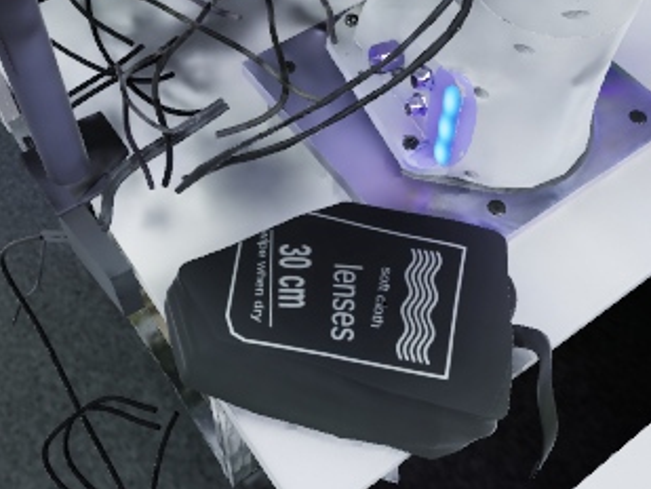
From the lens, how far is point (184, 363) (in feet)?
1.638

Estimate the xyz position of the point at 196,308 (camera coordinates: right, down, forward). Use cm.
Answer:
(-8.0, 4.0, 47.3)

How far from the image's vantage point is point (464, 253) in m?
0.500

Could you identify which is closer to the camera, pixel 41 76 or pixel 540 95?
pixel 41 76

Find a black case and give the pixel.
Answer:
(437,300)

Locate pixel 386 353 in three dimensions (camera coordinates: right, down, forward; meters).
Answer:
(0.036, 0.064, 0.464)

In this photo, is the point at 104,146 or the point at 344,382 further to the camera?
the point at 104,146

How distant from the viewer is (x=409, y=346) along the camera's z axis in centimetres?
46.6

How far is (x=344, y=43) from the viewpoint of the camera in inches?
24.98

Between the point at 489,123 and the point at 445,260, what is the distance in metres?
0.108

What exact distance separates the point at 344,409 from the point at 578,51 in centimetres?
26.2

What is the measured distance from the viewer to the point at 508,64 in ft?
1.633

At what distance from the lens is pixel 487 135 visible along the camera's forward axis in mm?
547

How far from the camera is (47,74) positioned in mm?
476

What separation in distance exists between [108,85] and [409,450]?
37.4 cm

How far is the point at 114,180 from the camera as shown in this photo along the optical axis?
1.903ft

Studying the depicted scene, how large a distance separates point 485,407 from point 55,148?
1.110 ft

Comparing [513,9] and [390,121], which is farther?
[390,121]
